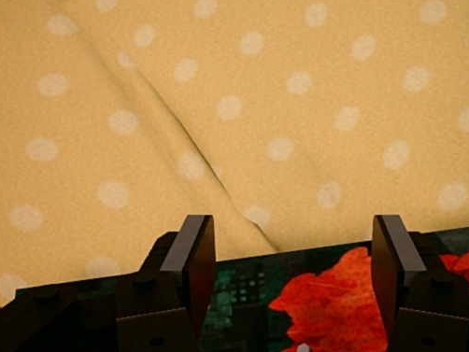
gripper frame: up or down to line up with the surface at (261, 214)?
down

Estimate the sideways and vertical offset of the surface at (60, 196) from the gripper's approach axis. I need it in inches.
4.0 inches to the left, 0.6 inches down

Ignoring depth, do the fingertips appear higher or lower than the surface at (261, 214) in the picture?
lower

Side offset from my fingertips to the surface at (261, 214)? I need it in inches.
0.5 inches to the left

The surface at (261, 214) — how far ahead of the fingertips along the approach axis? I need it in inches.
2.8 inches

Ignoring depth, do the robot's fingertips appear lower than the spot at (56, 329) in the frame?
no

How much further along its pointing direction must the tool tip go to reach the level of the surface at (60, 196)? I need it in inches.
3.4 inches

